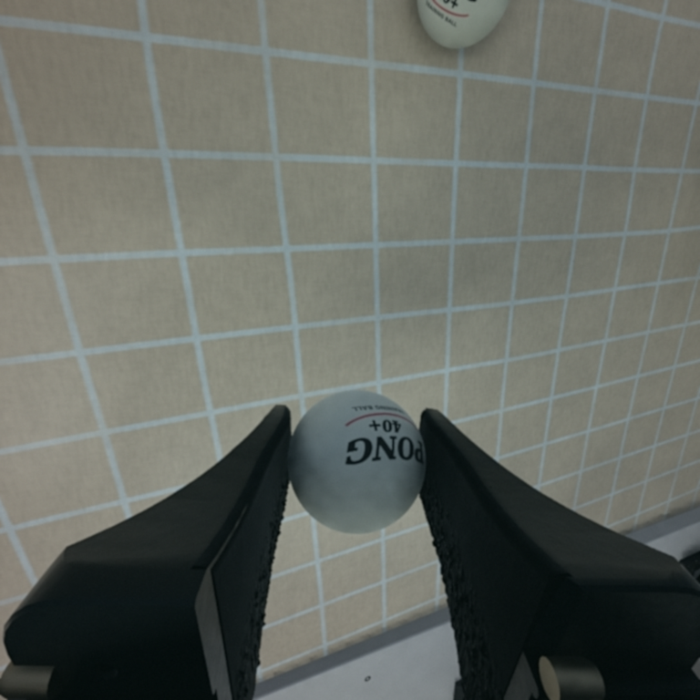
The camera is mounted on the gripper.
Operator: In this picture, how far from the camera is the white table tennis ball at (x=376, y=450)? A rough figure will do.
Robot: 9cm
Operator: Check whether the distance from the camera to the spot at pixel (x=105, y=271) exceeds 33cm. Return a boolean.
Robot: false
Operator: Determine the distance from the spot at pixel (x=92, y=226) to the white table tennis ball at (x=376, y=450). A rough figure will do.
Robot: 15cm
Operator: Is the distance from the camera to the spot at pixel (x=4, y=232) greater than the distance to the spot at pixel (x=396, y=620)? Return a boolean.
Robot: false
Operator: the camera and the spot at pixel (x=319, y=651) less than 60cm apart? Return a boolean.
Robot: true
Operator: How much further from the camera does the spot at pixel (x=276, y=329) appear to be than the spot at pixel (x=92, y=226)? A rough figure will do.
Robot: 4cm
Operator: What's the distance from my viewpoint to the spot at pixel (x=182, y=18)? A rough figure will do.
Robot: 14cm
